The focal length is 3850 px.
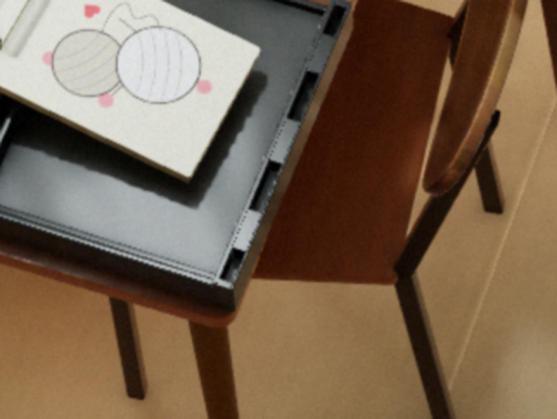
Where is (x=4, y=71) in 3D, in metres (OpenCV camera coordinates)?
(-0.298, -0.150, 4.181)

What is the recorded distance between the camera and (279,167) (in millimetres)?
4174

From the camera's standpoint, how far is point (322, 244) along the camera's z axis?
451.0cm

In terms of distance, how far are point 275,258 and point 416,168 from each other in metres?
0.202

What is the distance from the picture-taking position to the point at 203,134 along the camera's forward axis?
4.170m

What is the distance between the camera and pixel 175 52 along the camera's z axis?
4.205m

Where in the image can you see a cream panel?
(99,59)

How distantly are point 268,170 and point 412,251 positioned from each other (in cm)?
32.1

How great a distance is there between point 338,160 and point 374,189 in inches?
2.30

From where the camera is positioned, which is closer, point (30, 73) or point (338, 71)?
point (30, 73)

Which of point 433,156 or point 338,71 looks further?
point 338,71

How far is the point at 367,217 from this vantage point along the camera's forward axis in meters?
4.524

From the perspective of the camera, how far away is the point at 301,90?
422.1 cm

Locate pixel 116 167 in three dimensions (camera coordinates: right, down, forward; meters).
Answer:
(-0.177, -0.046, 4.207)

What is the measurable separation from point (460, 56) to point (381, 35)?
38.2 cm

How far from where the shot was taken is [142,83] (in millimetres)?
4188

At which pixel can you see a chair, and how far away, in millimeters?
(364, 101), 4593 millimeters

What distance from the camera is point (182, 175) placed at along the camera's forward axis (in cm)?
415.1
